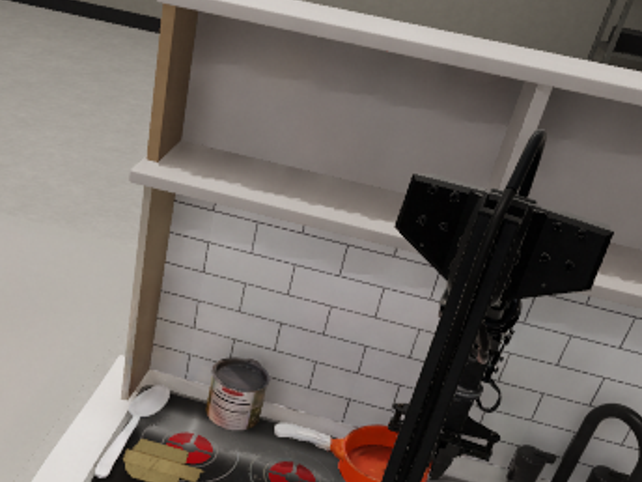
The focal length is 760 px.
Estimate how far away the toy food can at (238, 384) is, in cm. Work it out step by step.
True size: about 8.4 cm
Edges: (232, 429), (243, 358)
Size in pixels = sqrt((243 - 232)^2 + (429 - 358)^2) = 72 px
Depth = focal length * true size / size in pixels = 760 * 8.4 / 72 = 88.7 cm
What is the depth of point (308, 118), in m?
0.747
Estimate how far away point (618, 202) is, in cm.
71.5
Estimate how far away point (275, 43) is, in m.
0.720
